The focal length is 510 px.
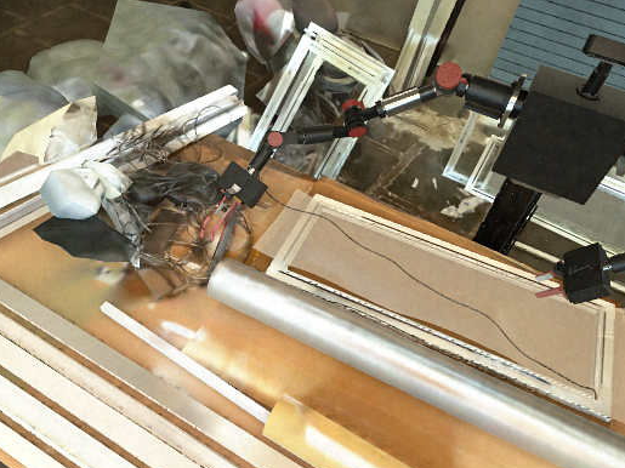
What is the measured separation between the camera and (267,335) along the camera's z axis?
1400mm

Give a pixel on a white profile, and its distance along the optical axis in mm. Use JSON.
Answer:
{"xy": [23, 414], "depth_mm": 1183}

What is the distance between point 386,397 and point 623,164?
3.066 feet

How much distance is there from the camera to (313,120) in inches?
117.27

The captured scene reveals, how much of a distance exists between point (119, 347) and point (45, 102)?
201.6 cm

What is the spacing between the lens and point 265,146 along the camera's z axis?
1.611 m

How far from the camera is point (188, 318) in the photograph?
1.411 meters

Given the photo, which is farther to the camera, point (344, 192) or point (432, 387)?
point (344, 192)

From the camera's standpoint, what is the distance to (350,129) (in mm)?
1669

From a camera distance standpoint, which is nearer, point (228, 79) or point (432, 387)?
point (432, 387)

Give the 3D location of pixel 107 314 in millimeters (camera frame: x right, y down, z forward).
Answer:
(-565, 222, 1385)

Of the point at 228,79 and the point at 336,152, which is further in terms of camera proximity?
the point at 228,79

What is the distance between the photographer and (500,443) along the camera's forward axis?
1.272m

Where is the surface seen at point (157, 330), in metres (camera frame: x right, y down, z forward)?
(-0.425, 0.264, 1.377)

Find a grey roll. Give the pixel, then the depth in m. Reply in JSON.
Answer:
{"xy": [562, 435], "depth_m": 1.192}

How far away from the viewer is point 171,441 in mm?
1179

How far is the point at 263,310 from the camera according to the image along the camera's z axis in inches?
53.41

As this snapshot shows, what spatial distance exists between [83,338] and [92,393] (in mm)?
159

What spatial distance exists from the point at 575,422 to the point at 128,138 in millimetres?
1620
